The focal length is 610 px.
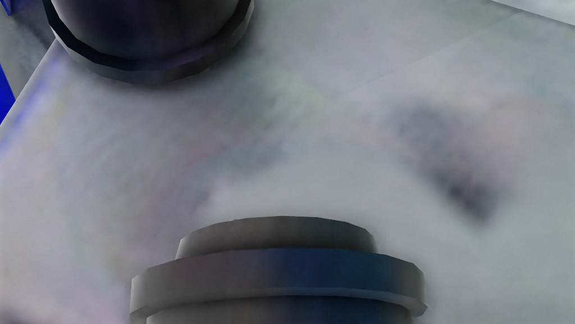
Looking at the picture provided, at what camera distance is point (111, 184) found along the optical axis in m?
0.127

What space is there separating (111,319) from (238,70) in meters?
0.060

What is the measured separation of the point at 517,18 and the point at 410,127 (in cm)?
4.2

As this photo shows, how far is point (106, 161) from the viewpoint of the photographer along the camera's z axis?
129 mm

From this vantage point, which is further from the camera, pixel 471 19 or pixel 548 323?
pixel 471 19

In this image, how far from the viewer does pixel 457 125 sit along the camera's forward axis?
13.5 centimetres

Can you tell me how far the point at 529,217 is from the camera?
0.126 m

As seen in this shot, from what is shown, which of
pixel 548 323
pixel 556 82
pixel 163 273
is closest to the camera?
pixel 163 273

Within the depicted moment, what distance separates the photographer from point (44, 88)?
136 mm

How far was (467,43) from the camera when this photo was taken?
14.4cm

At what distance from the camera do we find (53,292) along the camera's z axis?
4.61 inches

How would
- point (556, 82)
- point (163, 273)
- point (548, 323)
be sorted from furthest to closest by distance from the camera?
1. point (556, 82)
2. point (548, 323)
3. point (163, 273)

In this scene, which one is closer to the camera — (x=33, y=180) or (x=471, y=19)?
(x=33, y=180)

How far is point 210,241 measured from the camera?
8.6 cm

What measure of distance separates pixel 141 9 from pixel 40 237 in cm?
5.0

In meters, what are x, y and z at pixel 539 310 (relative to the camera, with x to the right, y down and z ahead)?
(0.049, 0.029, 0.118)

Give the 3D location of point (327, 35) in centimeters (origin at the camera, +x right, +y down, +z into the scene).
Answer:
(1.0, -3.0, 14.4)

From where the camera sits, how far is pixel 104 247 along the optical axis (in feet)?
0.397

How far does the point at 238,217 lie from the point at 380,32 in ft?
0.186

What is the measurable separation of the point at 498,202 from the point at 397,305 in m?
0.053

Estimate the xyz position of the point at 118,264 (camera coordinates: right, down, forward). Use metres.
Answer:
(-0.033, 0.020, 0.120)

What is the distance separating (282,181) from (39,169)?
5.1 cm

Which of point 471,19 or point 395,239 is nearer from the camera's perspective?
point 395,239
